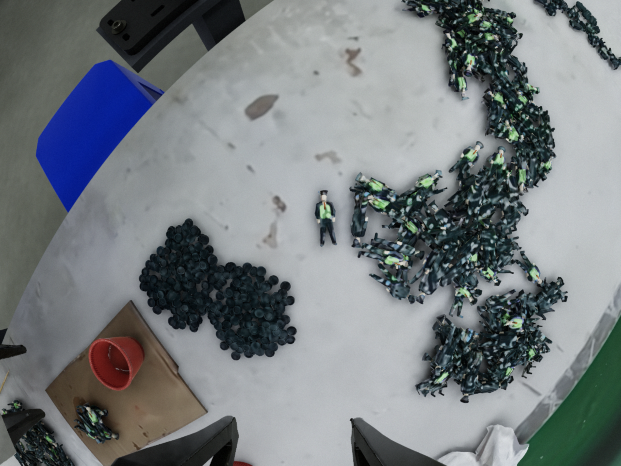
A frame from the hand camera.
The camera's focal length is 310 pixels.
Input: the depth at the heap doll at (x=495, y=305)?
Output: 19.2 cm
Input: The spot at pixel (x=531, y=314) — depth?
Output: 18.7 cm
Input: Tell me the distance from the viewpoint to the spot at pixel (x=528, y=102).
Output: 19.3 cm
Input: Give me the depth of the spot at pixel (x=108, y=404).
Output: 19.9 cm
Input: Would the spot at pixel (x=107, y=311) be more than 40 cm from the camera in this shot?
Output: No
